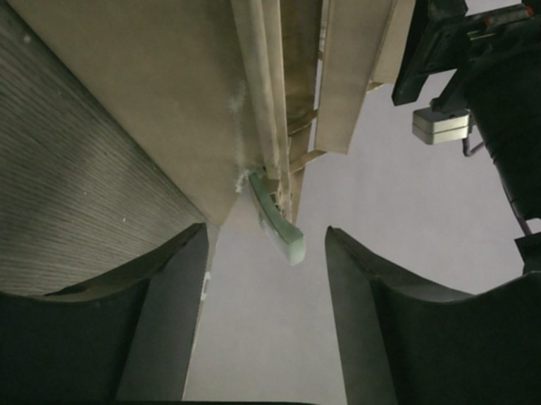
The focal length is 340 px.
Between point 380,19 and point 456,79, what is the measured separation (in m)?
0.073

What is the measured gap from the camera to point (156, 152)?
24.2 centimetres

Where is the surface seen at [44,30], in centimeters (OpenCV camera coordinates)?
(-9.4, -7.1, 14.0)

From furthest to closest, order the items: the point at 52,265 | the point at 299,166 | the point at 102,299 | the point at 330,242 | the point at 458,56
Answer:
the point at 299,166, the point at 458,56, the point at 52,265, the point at 330,242, the point at 102,299

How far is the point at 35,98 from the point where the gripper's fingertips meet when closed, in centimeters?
11.9

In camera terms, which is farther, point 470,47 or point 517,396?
point 470,47

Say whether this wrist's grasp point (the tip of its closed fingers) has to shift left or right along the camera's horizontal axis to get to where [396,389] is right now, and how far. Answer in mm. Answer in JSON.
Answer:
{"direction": "right", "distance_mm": 28}

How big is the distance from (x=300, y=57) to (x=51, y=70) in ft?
0.992

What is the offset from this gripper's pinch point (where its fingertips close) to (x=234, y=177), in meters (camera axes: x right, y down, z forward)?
(-0.023, -0.027, 0.096)

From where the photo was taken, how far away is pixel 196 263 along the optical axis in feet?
0.425

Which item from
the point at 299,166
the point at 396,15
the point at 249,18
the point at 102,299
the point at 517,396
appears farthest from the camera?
the point at 299,166

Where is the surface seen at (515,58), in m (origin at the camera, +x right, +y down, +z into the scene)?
(0.168, -0.100, 0.232)

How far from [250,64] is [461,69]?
0.678 feet

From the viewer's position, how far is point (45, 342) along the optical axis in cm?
4.8

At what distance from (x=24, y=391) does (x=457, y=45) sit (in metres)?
0.290

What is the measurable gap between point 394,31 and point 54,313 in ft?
1.492

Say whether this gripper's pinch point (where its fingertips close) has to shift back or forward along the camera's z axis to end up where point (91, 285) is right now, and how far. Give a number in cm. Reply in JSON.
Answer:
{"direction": "back", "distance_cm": 6.7}

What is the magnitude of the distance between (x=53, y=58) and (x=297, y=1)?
0.827 ft

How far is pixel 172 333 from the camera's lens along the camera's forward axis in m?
0.103

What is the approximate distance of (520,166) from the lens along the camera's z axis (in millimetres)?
226

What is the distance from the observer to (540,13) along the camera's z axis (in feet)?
0.853

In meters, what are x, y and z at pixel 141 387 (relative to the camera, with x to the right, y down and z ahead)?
(-0.031, 0.044, 0.080)

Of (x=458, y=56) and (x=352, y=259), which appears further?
(x=458, y=56)

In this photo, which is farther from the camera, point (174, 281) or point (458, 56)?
point (458, 56)

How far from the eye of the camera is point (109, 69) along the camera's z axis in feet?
0.503

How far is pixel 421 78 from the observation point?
0.280m

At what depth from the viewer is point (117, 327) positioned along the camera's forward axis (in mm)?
70
